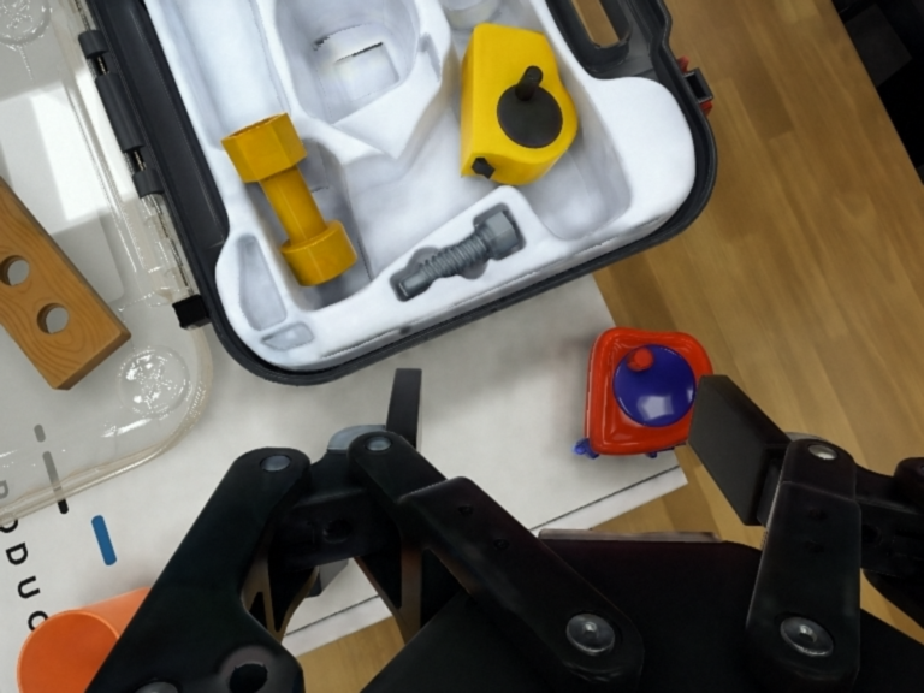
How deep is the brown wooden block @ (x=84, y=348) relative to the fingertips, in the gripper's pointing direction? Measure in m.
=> 0.101 meters.
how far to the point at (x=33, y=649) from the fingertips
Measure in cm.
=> 21.9 centimeters.
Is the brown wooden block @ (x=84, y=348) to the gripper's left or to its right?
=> Left.
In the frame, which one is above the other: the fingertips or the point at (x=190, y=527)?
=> The fingertips.
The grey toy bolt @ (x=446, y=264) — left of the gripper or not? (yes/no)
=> Yes.
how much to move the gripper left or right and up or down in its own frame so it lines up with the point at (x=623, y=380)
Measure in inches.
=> 1.7 inches right / 1.4 inches down.
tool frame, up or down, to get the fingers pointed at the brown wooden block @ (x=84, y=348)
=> Down.
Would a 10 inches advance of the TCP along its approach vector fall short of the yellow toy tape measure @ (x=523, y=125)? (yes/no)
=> No.
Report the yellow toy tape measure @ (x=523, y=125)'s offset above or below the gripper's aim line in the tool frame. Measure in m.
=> 0.066 meters up.
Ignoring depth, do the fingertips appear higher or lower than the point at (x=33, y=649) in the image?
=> Higher.
